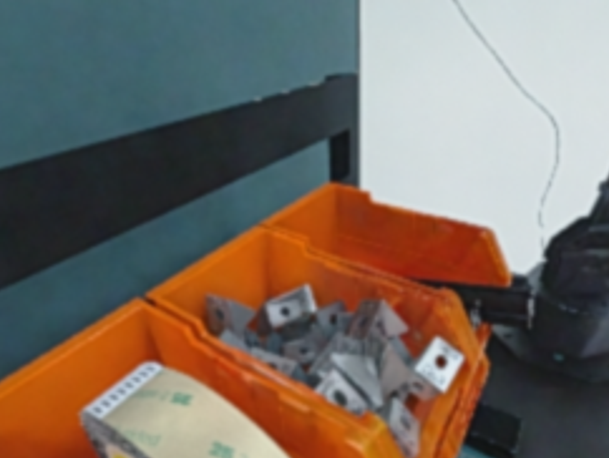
nearer the camera? the surface at (x=215, y=101) or the metal corner bracket at (x=237, y=315)
Answer: The metal corner bracket at (x=237, y=315)
From the camera's point of view, how much farther is the surface at (x=101, y=122) than the orange bin at (x=262, y=275)? (in millimeters)
Answer: ~61 mm
What is the depth value of the surface at (x=257, y=298)? (in millimeters)
Answer: ~295 mm
At what distance from the camera does the surface at (x=195, y=59) appear? (in millimeters)
Answer: ~432 mm
I want to know how far the surface at (x=61, y=361) is from the camera. (in millimeters)
Answer: ~174 mm
Work out how far the orange bin at (x=262, y=275) is from the surface at (x=101, y=122). (in millimeters)
Answer: ~210 mm
